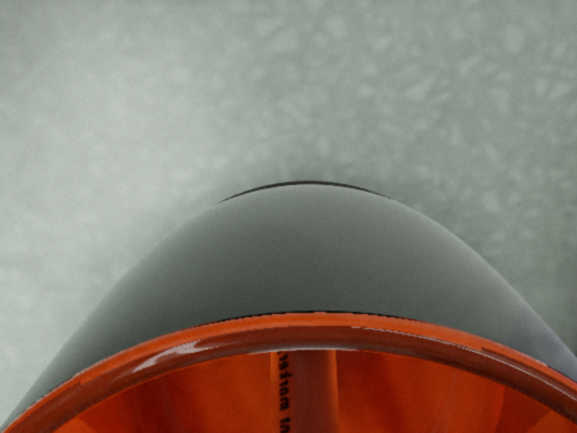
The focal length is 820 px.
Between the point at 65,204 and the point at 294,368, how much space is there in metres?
0.06

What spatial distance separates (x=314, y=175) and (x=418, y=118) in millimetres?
22

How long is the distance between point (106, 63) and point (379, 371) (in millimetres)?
78

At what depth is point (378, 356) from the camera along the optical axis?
6.30 inches

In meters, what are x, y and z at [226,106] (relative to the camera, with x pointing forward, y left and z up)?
(0.153, 0.011, 0.020)

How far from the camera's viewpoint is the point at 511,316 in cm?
9.1

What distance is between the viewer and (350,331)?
0.247ft

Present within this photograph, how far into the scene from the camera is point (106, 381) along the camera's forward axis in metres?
0.08

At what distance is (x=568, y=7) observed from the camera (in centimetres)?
14.7

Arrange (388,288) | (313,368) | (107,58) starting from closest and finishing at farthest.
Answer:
1. (388,288)
2. (313,368)
3. (107,58)

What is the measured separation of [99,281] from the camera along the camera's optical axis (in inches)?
6.43

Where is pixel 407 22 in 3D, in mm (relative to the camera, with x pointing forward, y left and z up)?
(148, -21, 35)

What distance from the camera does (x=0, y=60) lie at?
0.15m

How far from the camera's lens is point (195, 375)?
162 millimetres

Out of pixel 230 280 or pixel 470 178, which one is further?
pixel 470 178

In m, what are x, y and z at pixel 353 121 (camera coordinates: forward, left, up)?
(0.153, -0.012, 0.018)

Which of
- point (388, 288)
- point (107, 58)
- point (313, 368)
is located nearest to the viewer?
point (388, 288)

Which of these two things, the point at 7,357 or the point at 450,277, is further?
the point at 7,357

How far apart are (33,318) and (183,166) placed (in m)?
0.04

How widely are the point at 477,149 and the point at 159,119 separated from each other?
0.06 metres

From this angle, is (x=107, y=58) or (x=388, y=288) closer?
(x=388, y=288)

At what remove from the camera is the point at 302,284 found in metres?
0.08
